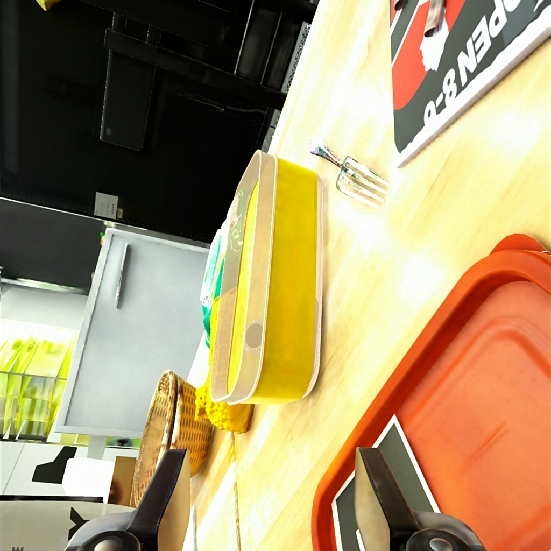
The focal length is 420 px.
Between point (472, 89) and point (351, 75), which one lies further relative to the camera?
point (351, 75)

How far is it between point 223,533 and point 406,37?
549 mm

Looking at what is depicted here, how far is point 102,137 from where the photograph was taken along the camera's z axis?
1392mm

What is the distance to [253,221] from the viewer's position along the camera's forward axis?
48.0 centimetres

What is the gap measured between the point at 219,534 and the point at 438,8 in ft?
1.891

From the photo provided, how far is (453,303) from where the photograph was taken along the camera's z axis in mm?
198

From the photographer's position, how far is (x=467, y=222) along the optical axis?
0.218 metres

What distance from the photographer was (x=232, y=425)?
0.477 meters

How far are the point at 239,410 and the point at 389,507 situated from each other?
1.350 feet

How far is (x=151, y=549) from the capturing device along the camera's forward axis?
0.282 ft

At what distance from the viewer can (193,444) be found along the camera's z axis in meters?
0.625

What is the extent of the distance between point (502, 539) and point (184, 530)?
0.129 metres

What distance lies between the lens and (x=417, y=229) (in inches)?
10.14

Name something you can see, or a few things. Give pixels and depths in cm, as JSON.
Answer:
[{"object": "metal fork", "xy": [317, 144], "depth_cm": 44.9}, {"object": "yellow container", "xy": [288, 272], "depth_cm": 35.1}]

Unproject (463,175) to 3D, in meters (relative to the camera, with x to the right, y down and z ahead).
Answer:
(0.102, -0.054, 0.228)

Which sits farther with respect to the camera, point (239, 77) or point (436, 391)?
point (239, 77)

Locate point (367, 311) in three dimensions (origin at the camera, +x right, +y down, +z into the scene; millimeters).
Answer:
(65, 25, 294)

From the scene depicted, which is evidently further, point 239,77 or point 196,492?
point 239,77
